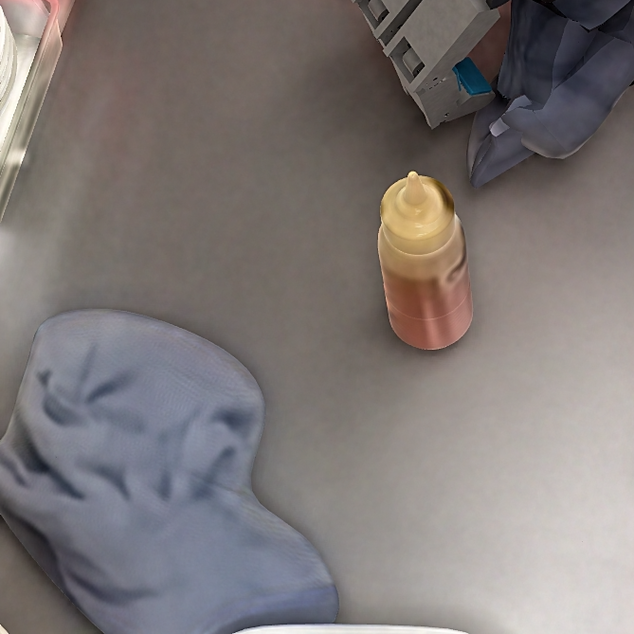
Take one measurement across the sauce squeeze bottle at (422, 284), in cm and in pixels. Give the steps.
Real span ≈ 4.1 cm
Edges: (384, 289), (469, 279)
Apparent span = √((469 - 384)² + (289 - 279)²) = 86 px
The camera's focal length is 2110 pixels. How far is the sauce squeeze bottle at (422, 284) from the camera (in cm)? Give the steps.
Distance from the camera = focal length · real span / apparent span = 2110 · 4.1 / 86 = 100.6 cm
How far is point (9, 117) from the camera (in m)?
1.14
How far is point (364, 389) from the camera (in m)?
1.04
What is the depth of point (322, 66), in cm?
113.9
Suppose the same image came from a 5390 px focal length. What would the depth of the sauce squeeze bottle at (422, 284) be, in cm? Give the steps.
Distance from the camera = focal length · real span / apparent span = 5390 · 4.1 / 86 = 257.0 cm
